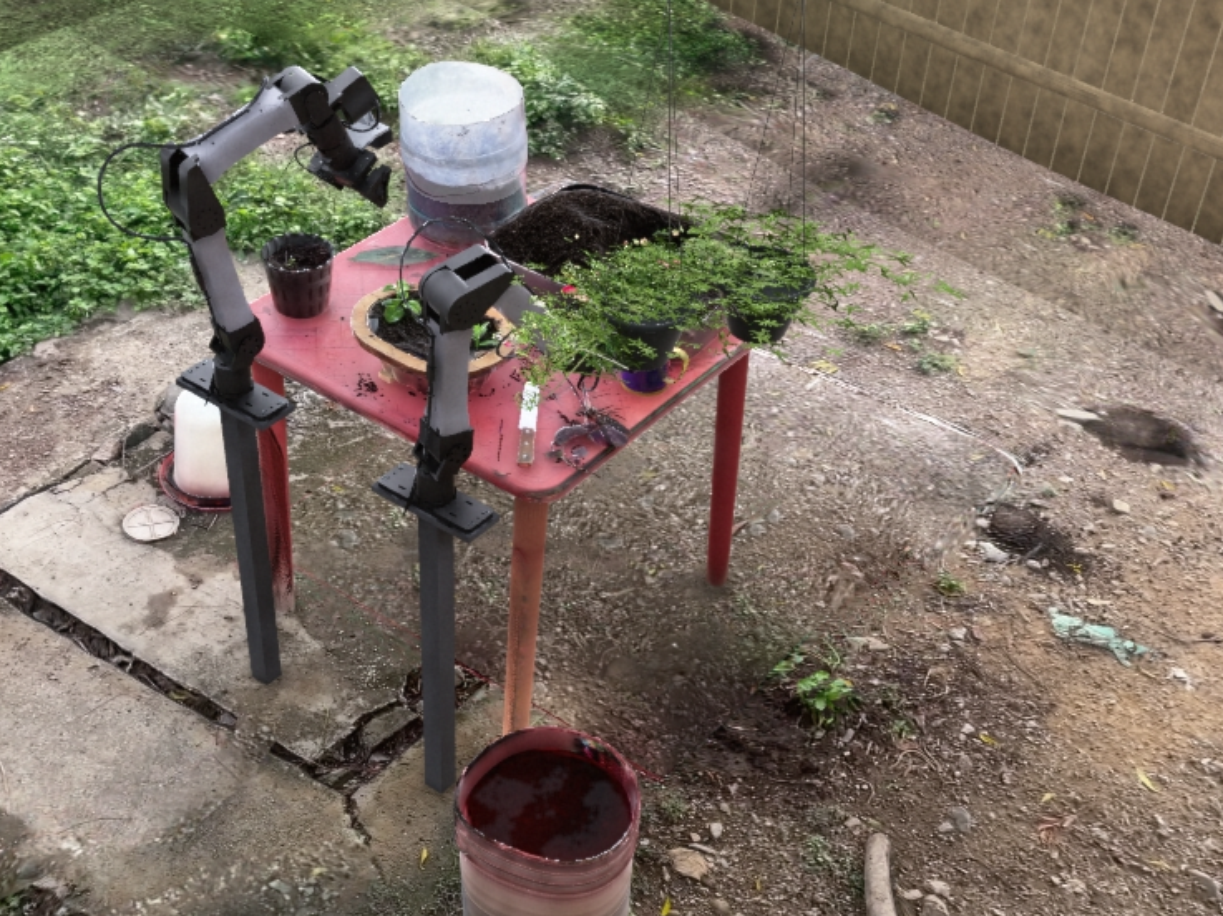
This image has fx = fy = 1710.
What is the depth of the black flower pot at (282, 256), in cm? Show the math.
Real size ~ 16.1 cm
Edges: (293, 234), (314, 316)
Apparent size = sqrt((314 - 293)**2 + (316 - 234)**2) = 85 px
Depth = focal length * real size / apparent size = 1710 * 16.1 / 85 = 323.9 cm
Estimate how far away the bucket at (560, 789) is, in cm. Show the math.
Real size ~ 28.7 cm
Edges: (459, 859), (632, 866)
Apparent size = sqrt((632 - 459)**2 + (866 - 859)**2) = 173 px
Depth = focal length * real size / apparent size = 1710 * 28.7 / 173 = 283.7 cm
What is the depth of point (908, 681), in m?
3.629
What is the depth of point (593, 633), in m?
3.658
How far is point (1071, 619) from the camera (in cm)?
380.6
